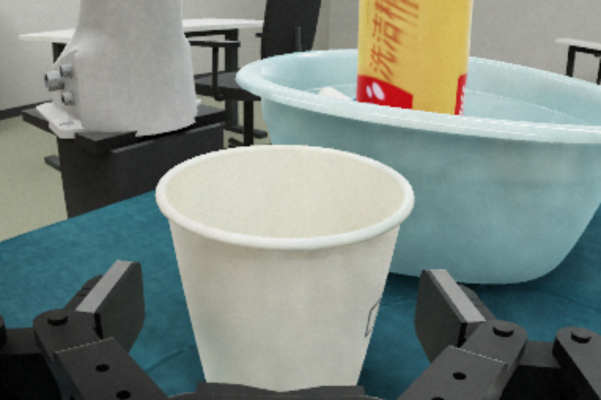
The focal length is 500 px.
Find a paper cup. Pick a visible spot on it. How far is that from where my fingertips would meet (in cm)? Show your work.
Where the fingertips would meet: pixel (280, 289), depth ≈ 15.2 cm
Paper cup: pixel (247, 271), depth ≈ 11.6 cm
Ahead = object depth − fingertip depth = 11.6 − 15.2 = -3.6 cm
Right of the fingertips ≈ -0.7 cm
Down from the fingertips ≈ -1.4 cm
Straight-line distance = √(ahead² + right² + down²) = √((-3.6)² + (-0.7)² + (-1.4)²) = 3.9 cm
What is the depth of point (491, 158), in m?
0.189
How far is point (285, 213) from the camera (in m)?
0.182
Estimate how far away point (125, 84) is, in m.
0.462
